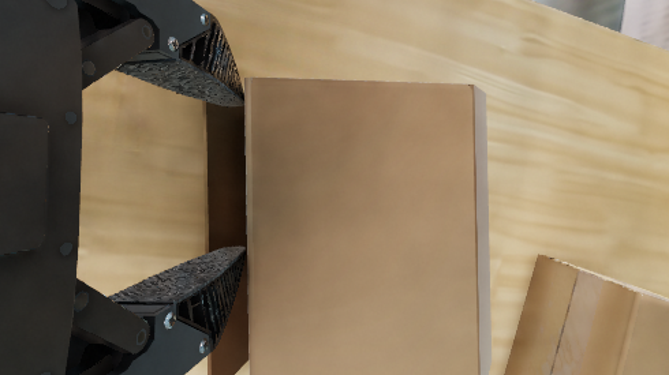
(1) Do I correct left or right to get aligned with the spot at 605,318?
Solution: right
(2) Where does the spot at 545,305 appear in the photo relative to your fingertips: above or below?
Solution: below
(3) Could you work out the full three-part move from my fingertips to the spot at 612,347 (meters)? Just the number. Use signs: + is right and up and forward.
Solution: [0.219, -0.114, 0.081]
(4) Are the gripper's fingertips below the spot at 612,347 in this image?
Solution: no
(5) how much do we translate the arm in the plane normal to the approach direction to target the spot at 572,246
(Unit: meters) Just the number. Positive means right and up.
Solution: [0.235, -0.067]
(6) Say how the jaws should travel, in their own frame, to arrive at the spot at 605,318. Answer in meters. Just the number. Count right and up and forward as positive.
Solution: [0.220, -0.099, 0.090]
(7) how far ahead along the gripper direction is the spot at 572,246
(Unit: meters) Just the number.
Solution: 0.175
